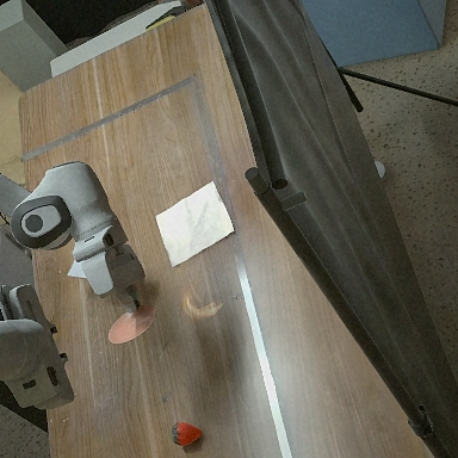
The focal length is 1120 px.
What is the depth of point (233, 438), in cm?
204.8
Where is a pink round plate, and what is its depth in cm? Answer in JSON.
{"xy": [128, 326], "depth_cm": 202.6}
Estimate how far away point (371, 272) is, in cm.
175.0
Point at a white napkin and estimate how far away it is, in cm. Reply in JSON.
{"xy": [200, 210], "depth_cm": 235.4}
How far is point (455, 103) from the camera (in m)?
3.31
